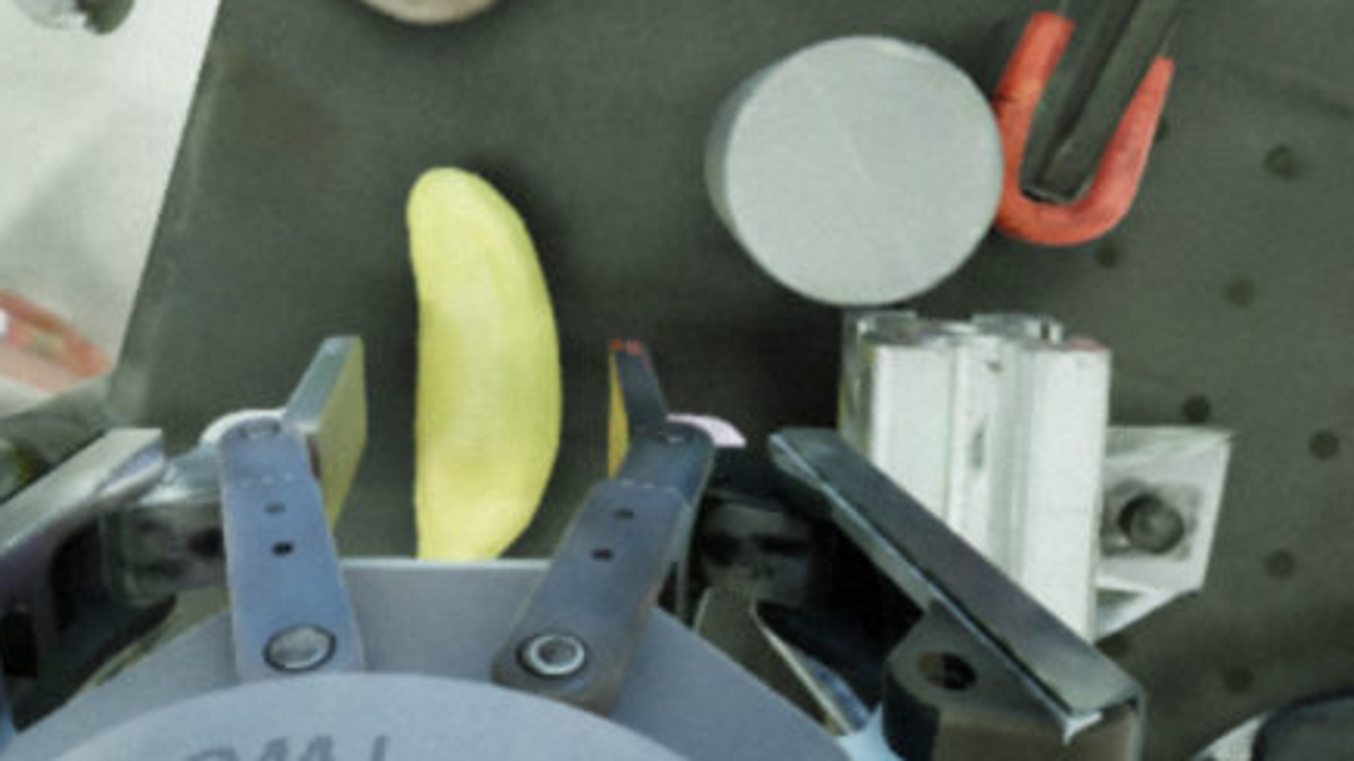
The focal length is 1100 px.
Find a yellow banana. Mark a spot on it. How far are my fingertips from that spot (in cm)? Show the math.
Where the fingertips would meet: at (491, 380), depth ≈ 20.8 cm
Yellow banana: at (461, 420), depth ≈ 22.2 cm
Forward = object depth - fingertip depth = 22.2 - 20.8 = 1.4 cm
Right of the fingertips ≈ -0.7 cm
Down from the fingertips ≈ 1.0 cm
Total distance = √(forward² + right² + down²) = √(1.4² + (-0.7)² + 1.0²) = 1.9 cm
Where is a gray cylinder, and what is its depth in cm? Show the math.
Pixel: (920, 153)
Edge pixels: (732, 235), (990, 106)
Size in the image = √((990 - 732)² + (235 - 106)²) = 288 px
Real size ≈ 4.4 cm
Distance = focal length × real size / size in the image = 1100 × 4.4 / 288 = 16.8 cm
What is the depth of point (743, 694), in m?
0.110
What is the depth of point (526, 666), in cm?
10.5
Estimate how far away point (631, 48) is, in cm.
24.0
